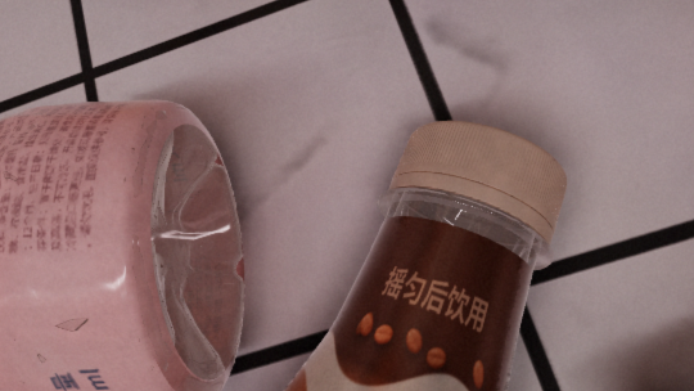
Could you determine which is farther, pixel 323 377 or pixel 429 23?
pixel 429 23

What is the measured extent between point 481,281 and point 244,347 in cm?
7.0

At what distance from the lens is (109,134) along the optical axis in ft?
0.347

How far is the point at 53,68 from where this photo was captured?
0.186m

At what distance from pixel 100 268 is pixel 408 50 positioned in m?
0.110

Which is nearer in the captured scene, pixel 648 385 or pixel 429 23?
pixel 648 385

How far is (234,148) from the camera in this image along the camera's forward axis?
0.561 ft

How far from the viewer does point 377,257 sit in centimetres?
12.6

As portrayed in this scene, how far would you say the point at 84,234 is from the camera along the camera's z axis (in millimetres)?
97

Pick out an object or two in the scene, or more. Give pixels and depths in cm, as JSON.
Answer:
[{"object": "pink plastic bottle", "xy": [139, 218], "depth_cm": 9.9}, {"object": "brown plastic bottle", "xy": [393, 378], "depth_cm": 10.8}]

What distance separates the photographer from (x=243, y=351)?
156 mm

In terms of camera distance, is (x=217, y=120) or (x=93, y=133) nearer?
(x=93, y=133)

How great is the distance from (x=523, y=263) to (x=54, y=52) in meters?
0.160

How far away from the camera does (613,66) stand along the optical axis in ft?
0.537

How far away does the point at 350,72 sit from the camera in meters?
0.173

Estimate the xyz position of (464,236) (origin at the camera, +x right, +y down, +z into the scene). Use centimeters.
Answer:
(2.3, 0.8, 11.9)

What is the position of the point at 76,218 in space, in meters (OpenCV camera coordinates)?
(-0.046, 0.004, 0.098)

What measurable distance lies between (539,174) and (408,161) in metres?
0.027
